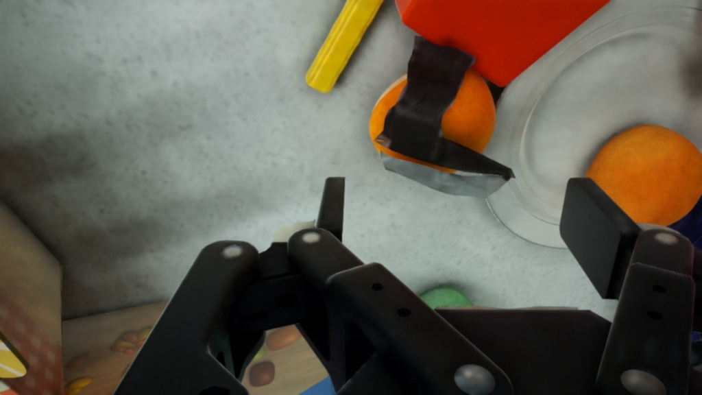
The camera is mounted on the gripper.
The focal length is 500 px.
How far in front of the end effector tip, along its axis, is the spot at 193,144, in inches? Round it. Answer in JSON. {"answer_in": 3}
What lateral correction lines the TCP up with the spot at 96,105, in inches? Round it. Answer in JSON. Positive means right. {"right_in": -6}
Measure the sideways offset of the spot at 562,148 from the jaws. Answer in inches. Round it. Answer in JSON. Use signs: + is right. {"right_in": 3}
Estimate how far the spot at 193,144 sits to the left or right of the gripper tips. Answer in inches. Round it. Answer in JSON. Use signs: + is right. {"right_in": -4}
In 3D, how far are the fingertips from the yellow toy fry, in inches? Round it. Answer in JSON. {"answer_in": 3}
